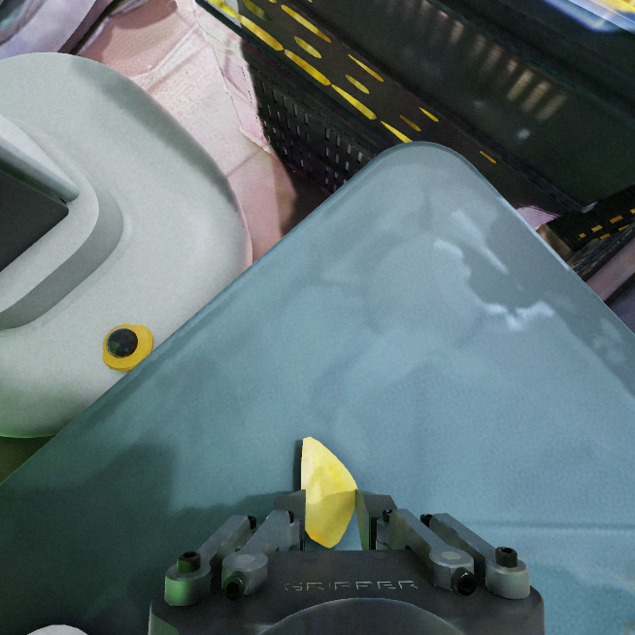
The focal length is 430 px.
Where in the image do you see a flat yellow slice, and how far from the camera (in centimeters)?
(323, 485), 21.9 centimeters

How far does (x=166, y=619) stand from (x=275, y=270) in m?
0.171

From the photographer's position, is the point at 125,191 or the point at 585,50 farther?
the point at 125,191

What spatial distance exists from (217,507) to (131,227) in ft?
1.679

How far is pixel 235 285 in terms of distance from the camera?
0.240 m

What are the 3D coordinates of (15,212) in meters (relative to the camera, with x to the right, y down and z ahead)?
(-0.327, -0.115, 0.479)

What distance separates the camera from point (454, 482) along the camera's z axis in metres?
0.230

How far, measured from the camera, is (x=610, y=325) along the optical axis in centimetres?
23.8

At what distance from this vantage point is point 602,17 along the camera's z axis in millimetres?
243

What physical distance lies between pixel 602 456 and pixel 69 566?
0.283m

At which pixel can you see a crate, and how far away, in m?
[314,132], 0.699 m

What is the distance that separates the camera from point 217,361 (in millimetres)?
236

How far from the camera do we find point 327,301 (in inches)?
9.42

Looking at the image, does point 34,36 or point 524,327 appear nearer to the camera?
point 524,327

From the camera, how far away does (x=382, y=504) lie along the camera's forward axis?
0.573 ft

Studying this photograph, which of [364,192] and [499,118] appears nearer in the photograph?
[364,192]

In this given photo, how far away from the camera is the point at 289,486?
0.229 meters

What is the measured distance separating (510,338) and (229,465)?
167 millimetres

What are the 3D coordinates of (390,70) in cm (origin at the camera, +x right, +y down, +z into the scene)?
(7.7, -25.9, 43.8)
